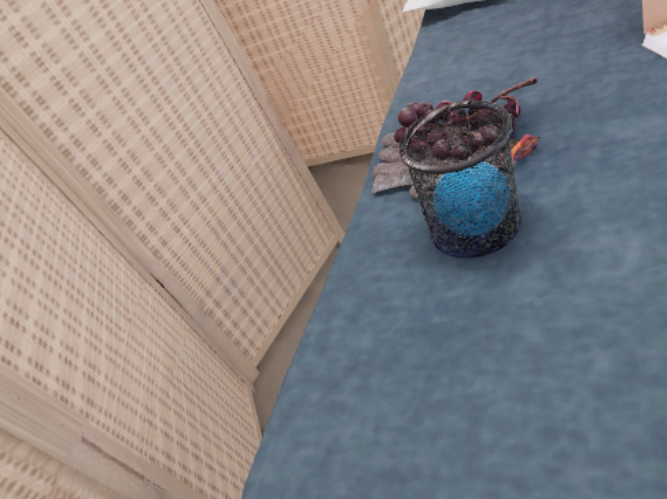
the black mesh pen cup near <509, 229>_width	7.8 cm
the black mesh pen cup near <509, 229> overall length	12.9 cm
